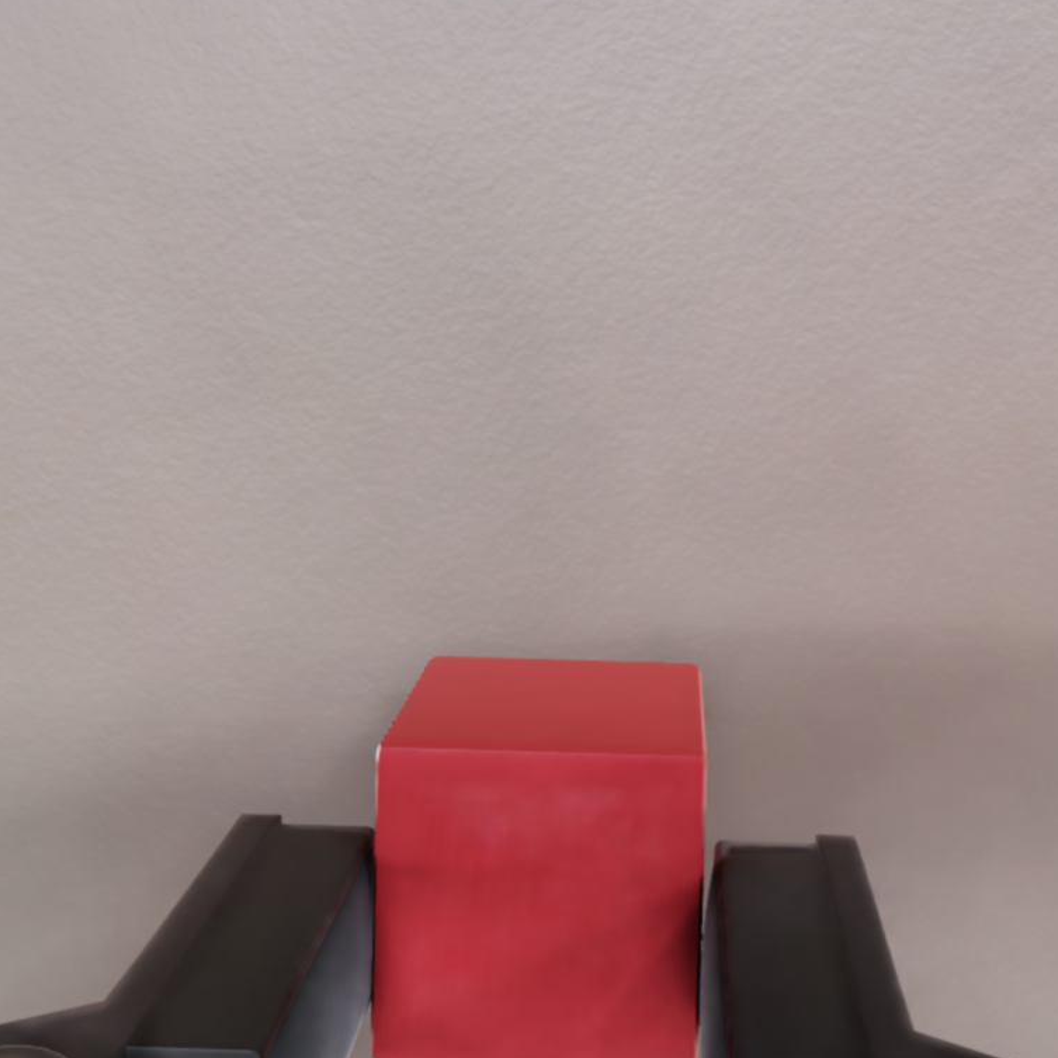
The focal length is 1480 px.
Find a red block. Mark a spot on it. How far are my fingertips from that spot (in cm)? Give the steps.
Where the fingertips would meet: pixel (544, 905), depth ≈ 16.7 cm
Red block: pixel (491, 760), depth ≈ 15.4 cm
Ahead = object depth - fingertip depth = 15.4 - 16.7 = -1.3 cm
Right of the fingertips ≈ -0.5 cm
Down from the fingertips ≈ -2.0 cm
Distance = sqrt(ahead^2 + right^2 + down^2) = sqrt((-1.3)^2 + (-0.5)^2 + (-2.0)^2) = 2.4 cm
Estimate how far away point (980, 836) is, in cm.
22.1
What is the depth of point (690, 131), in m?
0.216
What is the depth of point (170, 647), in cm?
22.0
